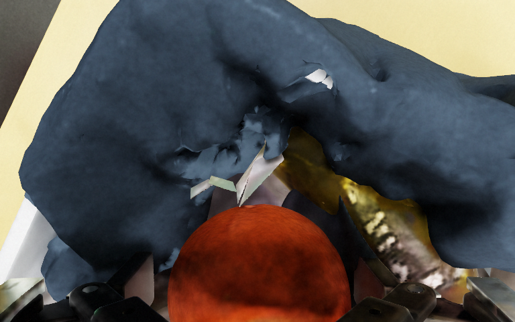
The gripper is lined up with the spot at pixel column 389, row 25 once it moves four inches right and five inches up.
The distance separating the spot at pixel column 485, row 56 from the fingertips is nine inches.
The separation between the fingertips and the spot at pixel column 513, row 49 measures ten inches.
In the pointing direction, the distance still to close between the jaws and the spot at pixel column 389, row 25 is five inches.
